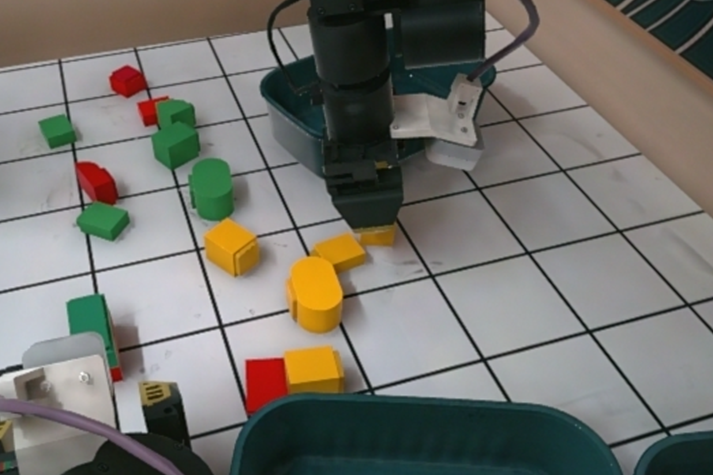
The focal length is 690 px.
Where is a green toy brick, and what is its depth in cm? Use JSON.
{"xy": [165, 149], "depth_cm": 73.4}
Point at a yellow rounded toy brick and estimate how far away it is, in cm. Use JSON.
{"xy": [318, 307], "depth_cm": 57.4}
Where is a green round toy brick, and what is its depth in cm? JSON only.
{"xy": [211, 184], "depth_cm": 68.5}
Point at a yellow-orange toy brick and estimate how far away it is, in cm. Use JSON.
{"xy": [235, 258], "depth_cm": 62.5}
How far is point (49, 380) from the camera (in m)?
0.365
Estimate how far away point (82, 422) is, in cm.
28.2
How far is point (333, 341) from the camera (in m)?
0.590
